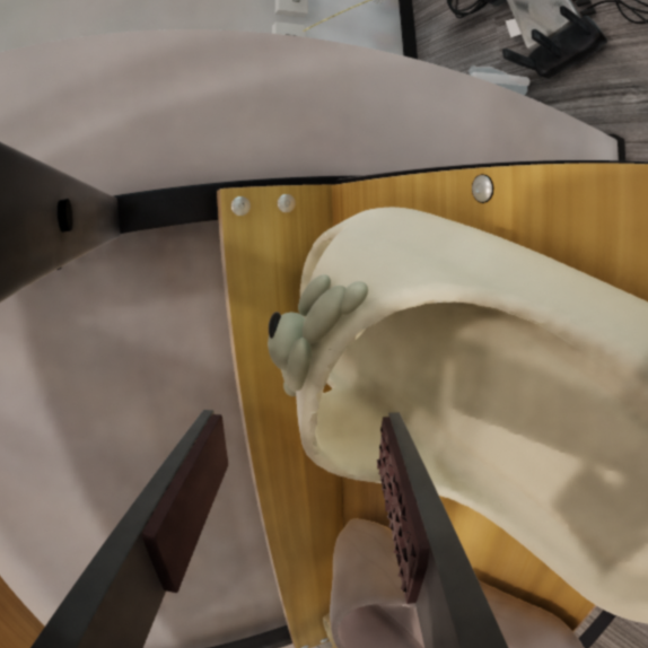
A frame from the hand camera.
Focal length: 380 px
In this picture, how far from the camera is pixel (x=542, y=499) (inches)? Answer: 3.8 in
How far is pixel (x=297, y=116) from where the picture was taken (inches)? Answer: 10.8 in
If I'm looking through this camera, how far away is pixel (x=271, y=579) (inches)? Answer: 15.9 in
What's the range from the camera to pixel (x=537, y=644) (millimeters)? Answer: 98 mm
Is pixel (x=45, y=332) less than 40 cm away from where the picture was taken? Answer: Yes
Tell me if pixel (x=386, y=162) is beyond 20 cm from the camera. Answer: Yes
